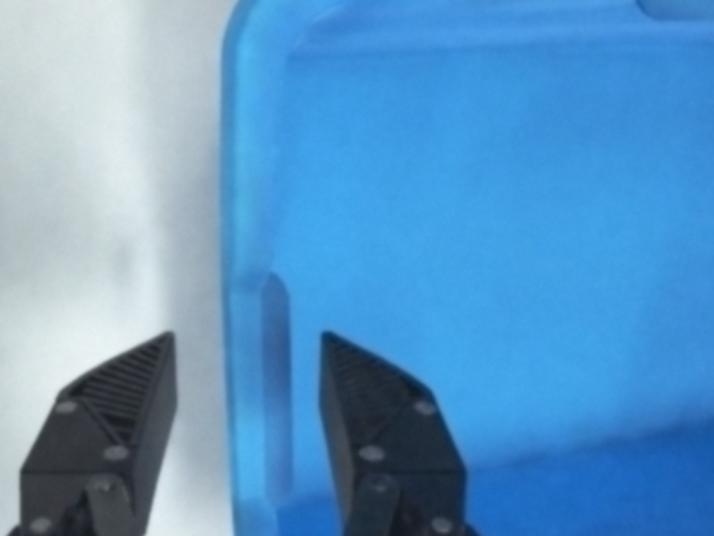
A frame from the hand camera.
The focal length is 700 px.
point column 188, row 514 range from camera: 28.8 centimetres
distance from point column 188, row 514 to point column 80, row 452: 15.5 centimetres
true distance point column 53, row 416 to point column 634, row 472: 28.4 centimetres
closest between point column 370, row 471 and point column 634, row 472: Point column 370, row 471
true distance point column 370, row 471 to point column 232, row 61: 9.6 centimetres
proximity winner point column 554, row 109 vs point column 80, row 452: Point column 80, row 452
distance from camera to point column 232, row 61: 16.0 centimetres
